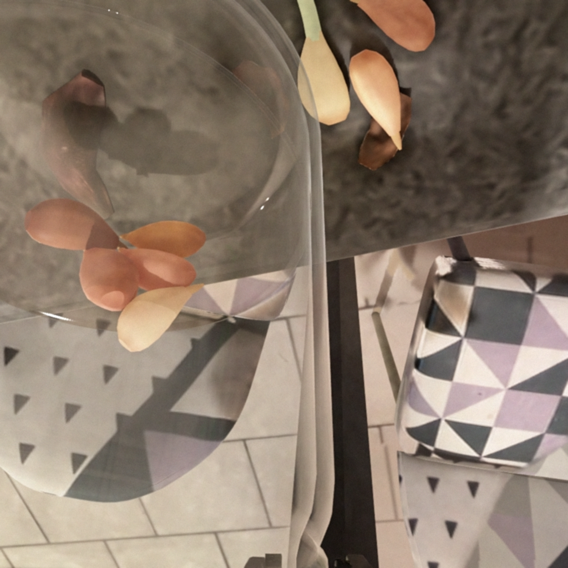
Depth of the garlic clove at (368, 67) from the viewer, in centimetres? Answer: Approx. 16.4 cm.
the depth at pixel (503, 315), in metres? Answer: Approx. 0.570 m.
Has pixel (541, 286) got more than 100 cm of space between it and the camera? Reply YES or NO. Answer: NO.
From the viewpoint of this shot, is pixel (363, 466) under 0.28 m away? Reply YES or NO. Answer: NO.
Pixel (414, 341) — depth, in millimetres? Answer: Approx. 633 mm.
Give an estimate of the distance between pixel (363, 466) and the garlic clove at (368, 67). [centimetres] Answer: Approx. 46.7 cm.
